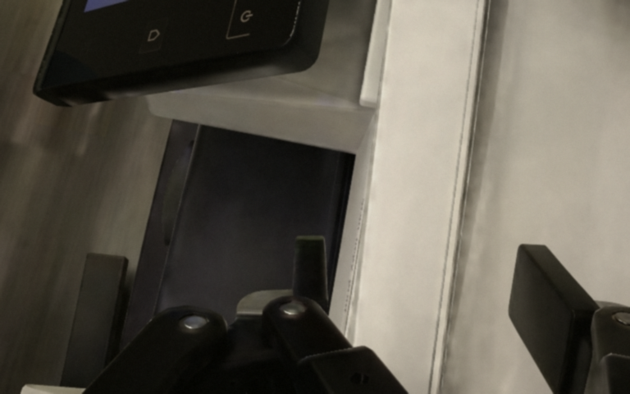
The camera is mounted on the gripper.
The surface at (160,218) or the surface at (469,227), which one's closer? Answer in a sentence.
The surface at (469,227) is the nearer one.
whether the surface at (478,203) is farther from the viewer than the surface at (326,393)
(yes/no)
yes
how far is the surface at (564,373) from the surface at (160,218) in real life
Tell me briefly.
roughly 44.8 centimeters
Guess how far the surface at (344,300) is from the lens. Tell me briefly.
Looks like 29.3 centimeters.
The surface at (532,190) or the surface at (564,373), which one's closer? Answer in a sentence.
The closer one is the surface at (564,373).
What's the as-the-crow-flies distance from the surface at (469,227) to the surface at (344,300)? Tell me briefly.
Somewhere around 7.0 centimeters.
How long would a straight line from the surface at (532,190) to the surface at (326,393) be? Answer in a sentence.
It's about 20.0 centimeters.
